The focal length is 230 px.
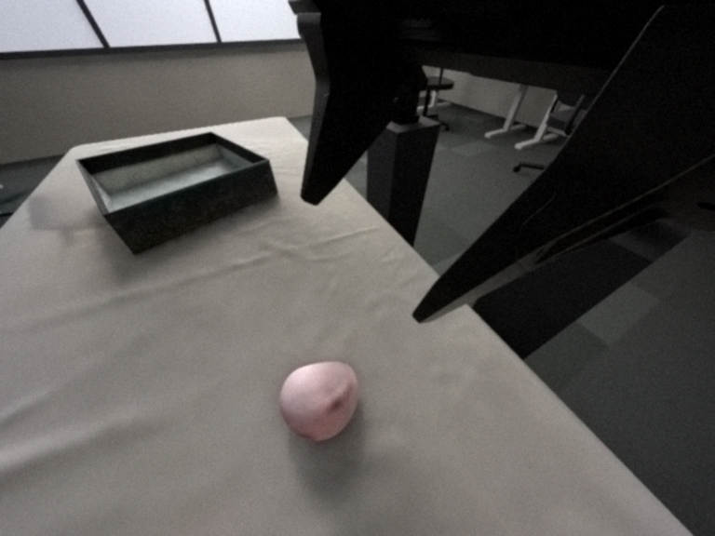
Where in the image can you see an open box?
[129, 195]

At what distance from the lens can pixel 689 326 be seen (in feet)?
3.50

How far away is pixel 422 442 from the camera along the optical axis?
0.665ft

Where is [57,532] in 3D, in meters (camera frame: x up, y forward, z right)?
(-0.192, 0.169, -0.218)

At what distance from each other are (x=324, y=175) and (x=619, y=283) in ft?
1.31

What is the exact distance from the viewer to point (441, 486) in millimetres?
184

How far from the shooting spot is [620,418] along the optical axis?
0.83 metres

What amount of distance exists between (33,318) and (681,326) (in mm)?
2060

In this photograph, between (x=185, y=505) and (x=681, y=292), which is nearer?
(x=185, y=505)

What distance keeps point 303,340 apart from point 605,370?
51.28 inches

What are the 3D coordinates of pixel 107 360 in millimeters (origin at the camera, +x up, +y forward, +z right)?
(-101, 253, -273)

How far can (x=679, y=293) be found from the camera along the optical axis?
3.910ft

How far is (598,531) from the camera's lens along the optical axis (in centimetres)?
16.6

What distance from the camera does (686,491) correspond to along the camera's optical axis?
0.70 m

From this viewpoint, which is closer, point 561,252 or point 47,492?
point 561,252

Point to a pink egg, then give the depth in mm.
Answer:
(323, 411), 174 mm

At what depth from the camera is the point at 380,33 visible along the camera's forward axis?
0.340 feet

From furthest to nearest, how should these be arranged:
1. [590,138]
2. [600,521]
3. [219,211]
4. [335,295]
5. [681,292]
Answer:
[681,292], [219,211], [335,295], [600,521], [590,138]

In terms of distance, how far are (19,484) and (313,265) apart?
31.5 cm
